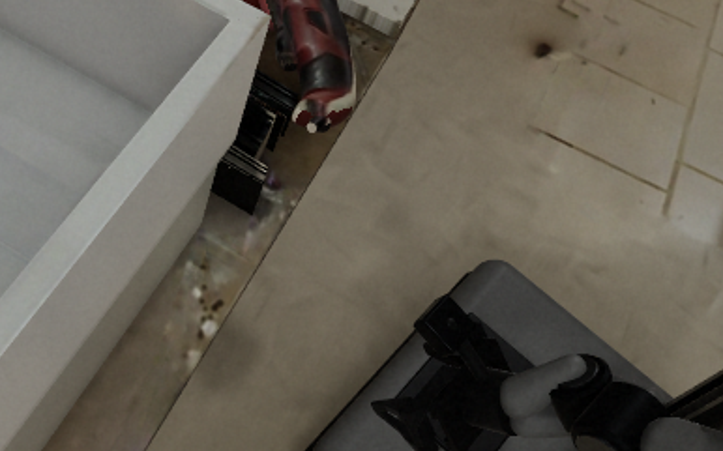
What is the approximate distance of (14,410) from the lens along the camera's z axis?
46.4 centimetres

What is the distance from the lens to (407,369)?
1.383 metres

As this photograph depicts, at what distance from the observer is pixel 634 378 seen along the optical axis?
1479mm

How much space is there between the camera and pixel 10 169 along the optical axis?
0.569 metres

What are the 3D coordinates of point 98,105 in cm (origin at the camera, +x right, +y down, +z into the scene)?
(-17.5, -8.0, 61.0)

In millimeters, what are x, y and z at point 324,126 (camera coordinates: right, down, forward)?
(-29, -78, 744)

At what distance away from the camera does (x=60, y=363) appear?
19.90 inches

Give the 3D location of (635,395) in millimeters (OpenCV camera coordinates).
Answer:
(220, 138, 817)

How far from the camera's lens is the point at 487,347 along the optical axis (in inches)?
37.25

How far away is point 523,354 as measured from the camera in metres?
1.446

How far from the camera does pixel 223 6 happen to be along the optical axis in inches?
20.62

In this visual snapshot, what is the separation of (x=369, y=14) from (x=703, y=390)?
59.3 cm

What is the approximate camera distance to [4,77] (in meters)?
0.601
